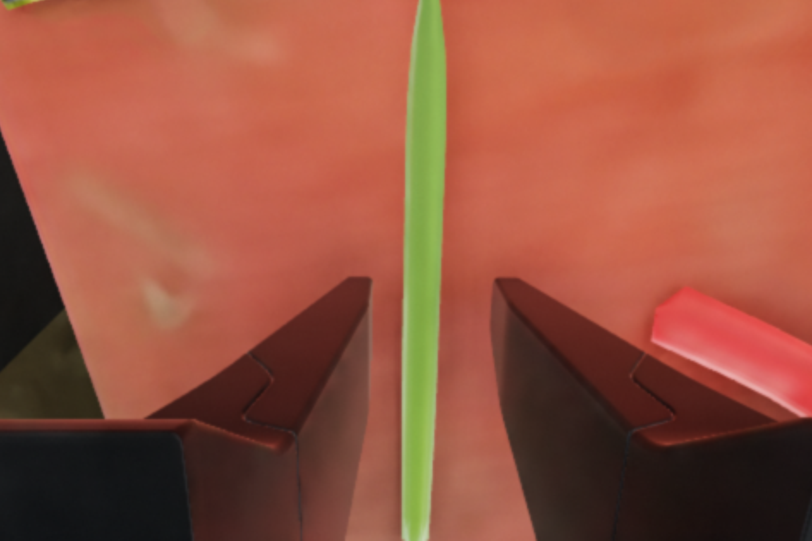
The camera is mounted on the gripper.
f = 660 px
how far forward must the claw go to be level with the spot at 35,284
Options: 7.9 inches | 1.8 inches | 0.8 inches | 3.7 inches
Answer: 7.9 inches
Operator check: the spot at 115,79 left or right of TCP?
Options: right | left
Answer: left
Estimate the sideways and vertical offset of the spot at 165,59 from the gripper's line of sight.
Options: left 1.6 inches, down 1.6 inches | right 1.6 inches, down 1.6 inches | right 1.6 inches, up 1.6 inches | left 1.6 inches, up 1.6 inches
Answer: left 1.6 inches, up 1.6 inches
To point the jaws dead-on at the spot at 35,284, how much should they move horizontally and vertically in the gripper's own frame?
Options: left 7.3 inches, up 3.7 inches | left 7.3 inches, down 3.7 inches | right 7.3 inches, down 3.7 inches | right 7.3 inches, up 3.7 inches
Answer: left 7.3 inches, down 3.7 inches
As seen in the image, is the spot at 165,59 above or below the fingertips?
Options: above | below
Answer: above
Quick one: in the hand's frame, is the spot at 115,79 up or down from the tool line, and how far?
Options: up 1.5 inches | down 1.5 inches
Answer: up 1.5 inches
